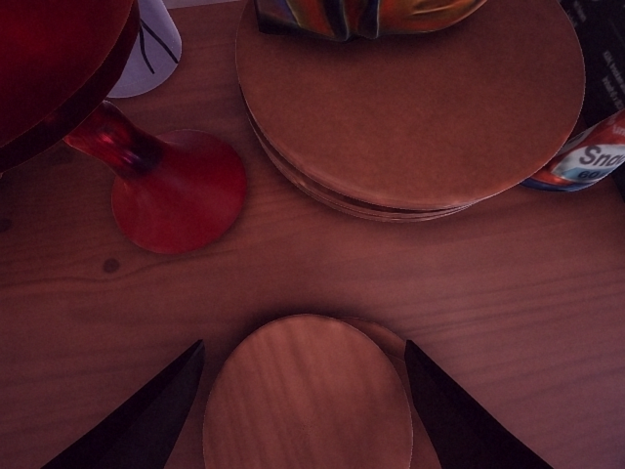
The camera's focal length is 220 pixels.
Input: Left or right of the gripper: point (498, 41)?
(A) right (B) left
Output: A
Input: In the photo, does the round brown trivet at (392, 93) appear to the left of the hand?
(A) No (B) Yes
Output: A
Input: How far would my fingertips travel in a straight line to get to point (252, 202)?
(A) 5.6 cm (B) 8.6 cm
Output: B
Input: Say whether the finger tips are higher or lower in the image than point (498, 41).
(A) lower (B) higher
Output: A
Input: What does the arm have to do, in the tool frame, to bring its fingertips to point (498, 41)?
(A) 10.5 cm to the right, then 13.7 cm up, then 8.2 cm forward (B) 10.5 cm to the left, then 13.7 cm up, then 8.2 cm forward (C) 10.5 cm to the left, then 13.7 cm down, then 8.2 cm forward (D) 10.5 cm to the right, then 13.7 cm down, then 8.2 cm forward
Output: A
